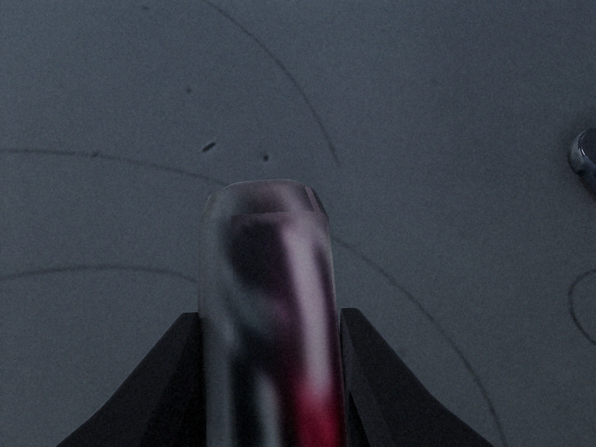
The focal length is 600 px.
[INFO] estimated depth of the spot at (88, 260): 21.8 cm
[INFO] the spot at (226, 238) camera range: 11.1 cm
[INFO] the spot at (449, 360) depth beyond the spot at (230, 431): 10.9 cm
